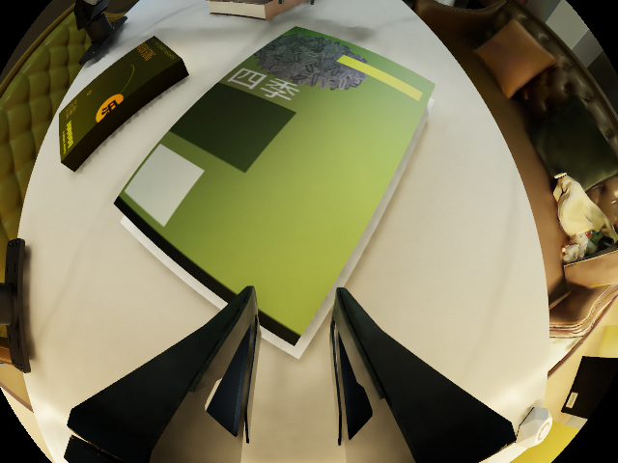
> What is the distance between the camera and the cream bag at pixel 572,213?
Roughly 48.4 centimetres.
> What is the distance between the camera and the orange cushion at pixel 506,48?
Roughly 60.9 centimetres.
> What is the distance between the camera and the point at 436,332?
Roughly 18.4 centimetres.
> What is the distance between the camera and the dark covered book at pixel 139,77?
Roughly 21.5 centimetres.
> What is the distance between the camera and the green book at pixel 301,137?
Roughly 15.8 centimetres.
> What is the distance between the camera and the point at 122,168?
Roughly 21.4 centimetres.
